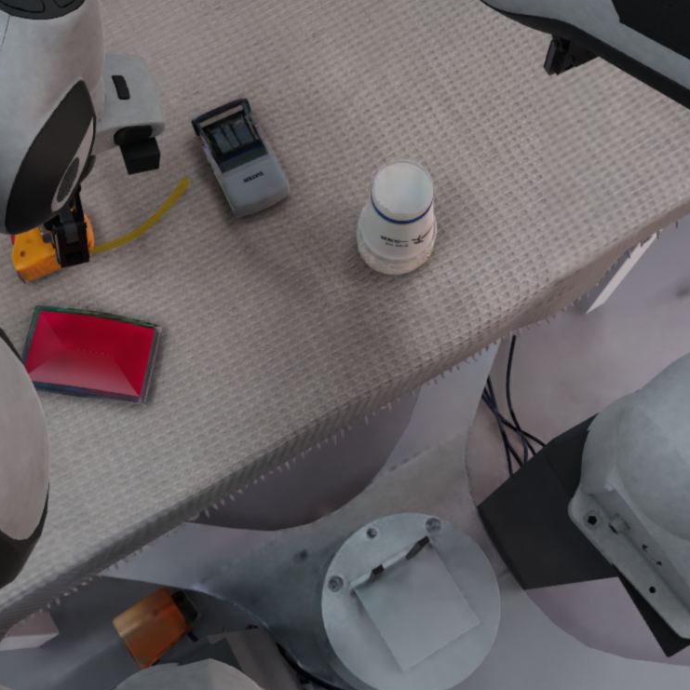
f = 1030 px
What's the distance from my viewpoint to the spot at pixel column 531, row 546 (inches)?
Answer: 51.7 inches
What's the depth to the paper cup at column 392, row 216 (inches)?
Answer: 35.0 inches
Check if the spot at pixel column 573, row 462 is closer to camera than the spot at pixel column 126, row 115.
Answer: no
What depth does the camera see the grey roller stamp at column 241, row 162 at (inches)?
Answer: 39.2 inches
From where this photo was taken, how far away is the spot at pixel column 538, row 528 (inches)?
Answer: 47.8 inches
